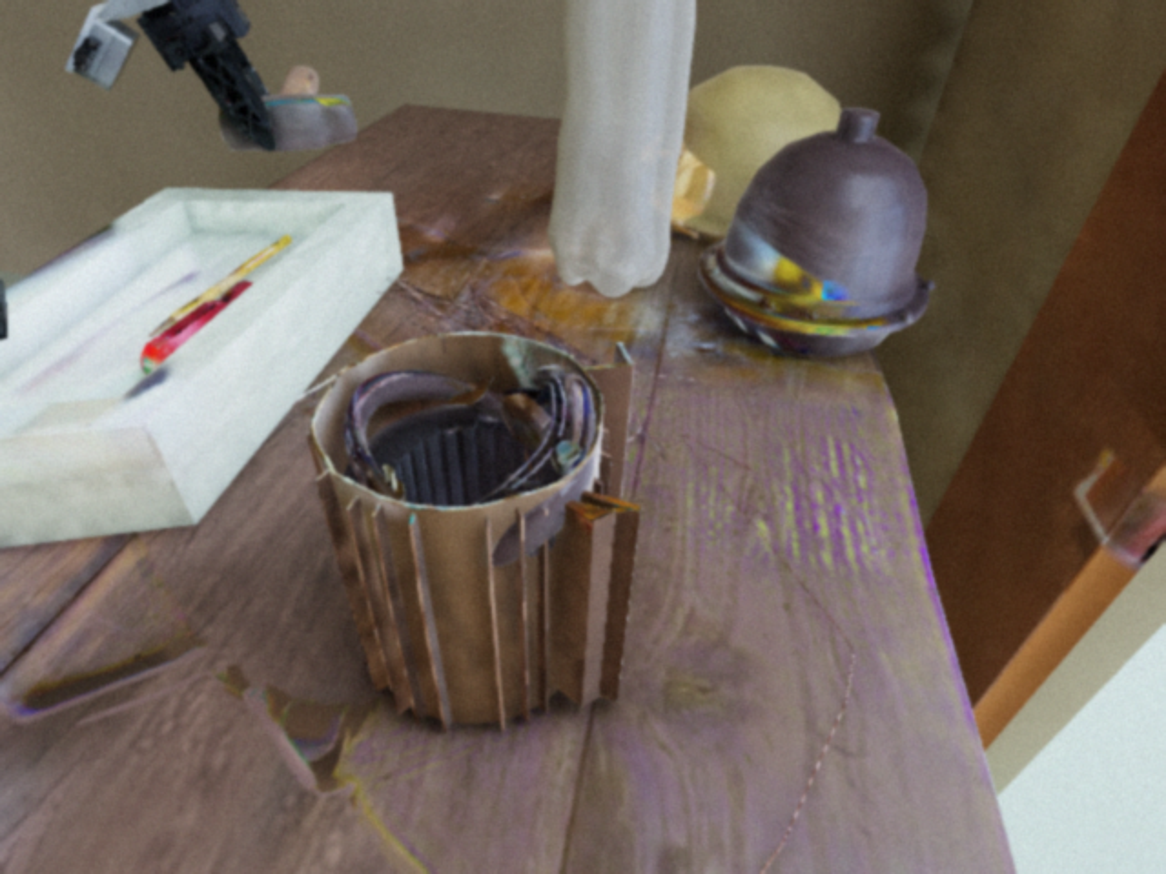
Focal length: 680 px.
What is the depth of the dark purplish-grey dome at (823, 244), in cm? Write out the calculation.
Physical size ≈ 16.7 cm
Endpoints: (765, 163), (888, 335)
Size in the image = √((888 - 765)² + (335 - 163)²) = 211 px
Depth = focal length × physical size / size in the image = 680 × 16.7 / 211 = 53.8 cm
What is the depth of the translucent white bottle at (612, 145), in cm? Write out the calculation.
Physical size ≈ 10.4 cm
Endpoints: (557, 141), (681, 150)
Size in the image = √((681 - 557)² + (150 - 141)²) = 124 px
Depth = focal length × physical size / size in the image = 680 × 10.4 / 124 = 57.0 cm
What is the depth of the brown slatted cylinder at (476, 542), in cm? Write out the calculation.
Physical size ≈ 17.5 cm
Endpoints: (468, 331), (483, 722)
Size in the image = √((483 - 468)² + (722 - 331)²) = 391 px
Depth = focal length × physical size / size in the image = 680 × 17.5 / 391 = 30.4 cm
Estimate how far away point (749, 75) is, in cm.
70.2
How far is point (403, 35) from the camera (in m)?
1.564
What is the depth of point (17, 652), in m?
0.329
